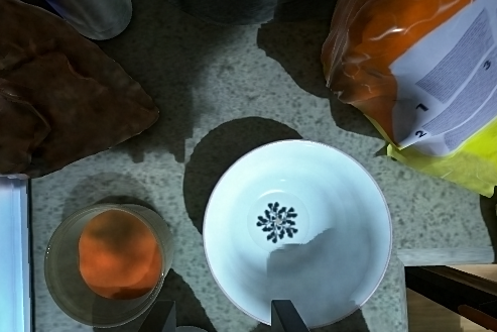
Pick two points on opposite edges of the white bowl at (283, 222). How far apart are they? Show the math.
Real size ≈ 14.8 cm
Edge pixels: (202, 234), (391, 234)
Size in pixels = 391 - 202 = 189 px
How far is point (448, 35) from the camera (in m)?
0.117
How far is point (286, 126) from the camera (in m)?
0.234
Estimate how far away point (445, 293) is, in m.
0.490
